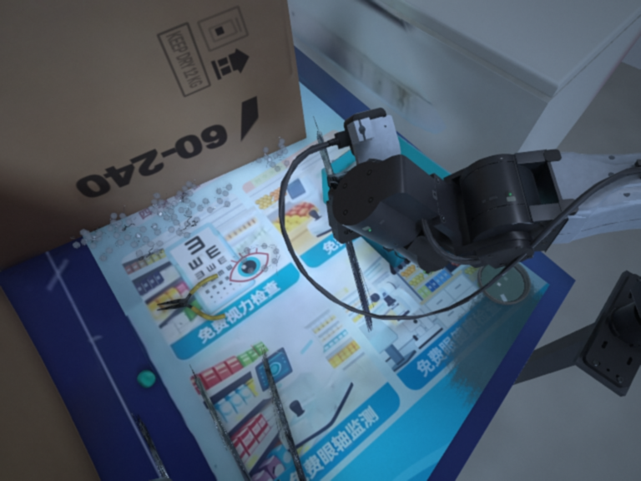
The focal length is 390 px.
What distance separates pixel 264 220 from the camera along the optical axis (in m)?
0.78

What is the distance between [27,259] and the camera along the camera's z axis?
29.63 inches

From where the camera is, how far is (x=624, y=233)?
1575mm

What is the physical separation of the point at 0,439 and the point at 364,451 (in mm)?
467

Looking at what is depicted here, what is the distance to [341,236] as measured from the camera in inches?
17.15

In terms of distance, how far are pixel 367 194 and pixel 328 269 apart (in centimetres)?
43.2

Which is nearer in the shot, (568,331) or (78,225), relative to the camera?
(78,225)

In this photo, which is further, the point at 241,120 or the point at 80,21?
the point at 241,120

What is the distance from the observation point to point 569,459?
1.22 metres

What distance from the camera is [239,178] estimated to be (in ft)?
2.73

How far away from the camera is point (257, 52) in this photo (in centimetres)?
64.0

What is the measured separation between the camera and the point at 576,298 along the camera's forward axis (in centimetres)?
145.6

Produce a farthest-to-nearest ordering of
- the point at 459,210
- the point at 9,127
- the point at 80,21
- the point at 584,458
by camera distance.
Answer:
the point at 584,458, the point at 9,127, the point at 80,21, the point at 459,210

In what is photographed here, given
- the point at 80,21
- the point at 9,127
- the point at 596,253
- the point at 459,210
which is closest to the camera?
the point at 459,210

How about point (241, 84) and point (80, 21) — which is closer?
point (80, 21)

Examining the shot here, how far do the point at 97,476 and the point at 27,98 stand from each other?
1.787ft

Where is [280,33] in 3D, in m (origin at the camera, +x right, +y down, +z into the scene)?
(-0.064, -0.335, 0.635)

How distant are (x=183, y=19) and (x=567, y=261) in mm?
1564

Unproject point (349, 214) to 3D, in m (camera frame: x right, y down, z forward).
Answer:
(0.023, -0.021, 0.315)

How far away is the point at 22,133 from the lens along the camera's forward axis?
55.6 cm

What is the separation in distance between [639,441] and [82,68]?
173.6 centimetres

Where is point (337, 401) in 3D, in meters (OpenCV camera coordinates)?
(0.027, 0.256, 0.624)

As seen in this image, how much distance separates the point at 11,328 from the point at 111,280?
0.16m
